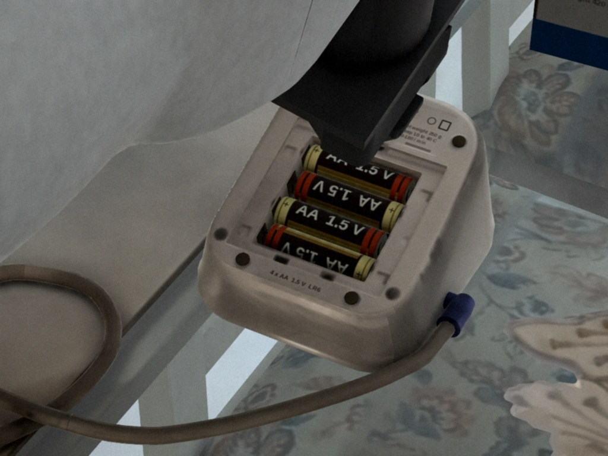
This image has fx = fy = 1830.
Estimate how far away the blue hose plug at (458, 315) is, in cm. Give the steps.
Actual size ≈ 1.2 cm
Opposite edges: (444, 309), (468, 319)
Apparent size = √((468 − 444)² + (319 − 309)²) = 26 px
Distance = focal length × actual size ÷ apparent size = 1830 × 1.2 ÷ 26 = 84.5 cm
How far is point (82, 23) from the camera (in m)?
0.419
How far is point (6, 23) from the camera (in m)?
0.400
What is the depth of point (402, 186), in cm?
79.7
